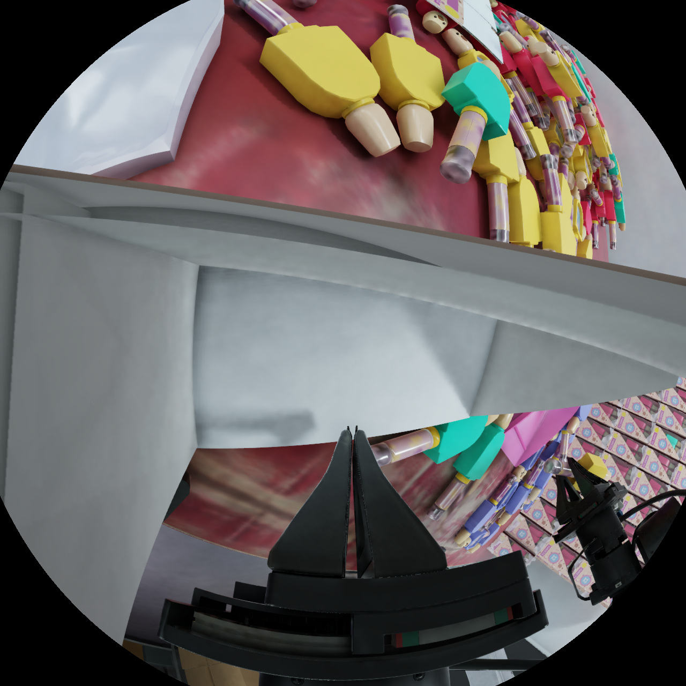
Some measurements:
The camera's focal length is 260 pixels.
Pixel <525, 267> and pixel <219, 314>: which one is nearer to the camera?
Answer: pixel <525, 267>
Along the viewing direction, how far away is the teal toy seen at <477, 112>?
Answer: 11.8 cm
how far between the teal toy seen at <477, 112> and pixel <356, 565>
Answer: 52.1 cm
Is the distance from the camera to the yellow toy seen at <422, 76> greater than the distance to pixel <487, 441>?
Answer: no
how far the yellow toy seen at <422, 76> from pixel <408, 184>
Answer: 9.8 cm
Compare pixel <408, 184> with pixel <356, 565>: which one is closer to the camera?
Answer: pixel <408, 184>
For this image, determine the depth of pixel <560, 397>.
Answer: 13.3 cm
